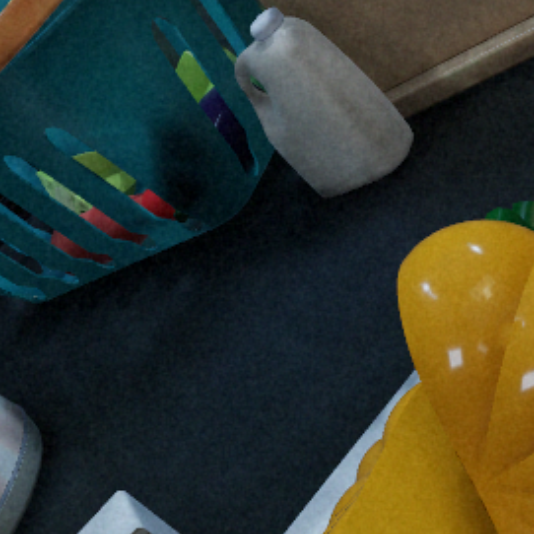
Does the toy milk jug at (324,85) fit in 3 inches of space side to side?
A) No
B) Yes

B

